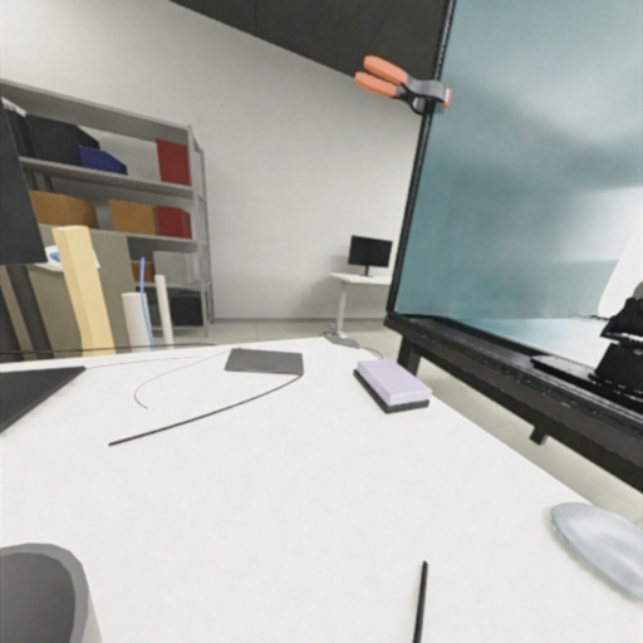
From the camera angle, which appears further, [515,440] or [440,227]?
[515,440]

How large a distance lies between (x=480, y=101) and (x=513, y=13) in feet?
0.563

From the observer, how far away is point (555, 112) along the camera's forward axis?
58.8 cm

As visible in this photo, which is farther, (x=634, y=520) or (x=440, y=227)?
(x=634, y=520)

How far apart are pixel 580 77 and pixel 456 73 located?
45.0 centimetres

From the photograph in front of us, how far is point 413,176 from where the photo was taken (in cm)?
53.0

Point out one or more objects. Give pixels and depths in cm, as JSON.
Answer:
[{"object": "box", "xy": [388, 391], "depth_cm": 25.1}, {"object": "black cable", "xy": [422, 595], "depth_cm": 11.0}]

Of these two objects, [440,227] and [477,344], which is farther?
[440,227]

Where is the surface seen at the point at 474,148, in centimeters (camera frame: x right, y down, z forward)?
(40.8, -46.2, 54.5)

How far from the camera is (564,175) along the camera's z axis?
0.672m

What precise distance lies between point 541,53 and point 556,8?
0.084 metres

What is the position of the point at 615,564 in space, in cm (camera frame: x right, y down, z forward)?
(18.2, 15.0, 12.6)

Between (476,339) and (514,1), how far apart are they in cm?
77.9

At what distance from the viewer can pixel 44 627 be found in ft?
0.197

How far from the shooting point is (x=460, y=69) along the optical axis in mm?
474

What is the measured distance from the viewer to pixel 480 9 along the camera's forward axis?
1.472 ft

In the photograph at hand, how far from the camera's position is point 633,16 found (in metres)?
0.571

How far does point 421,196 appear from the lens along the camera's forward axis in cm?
54.1
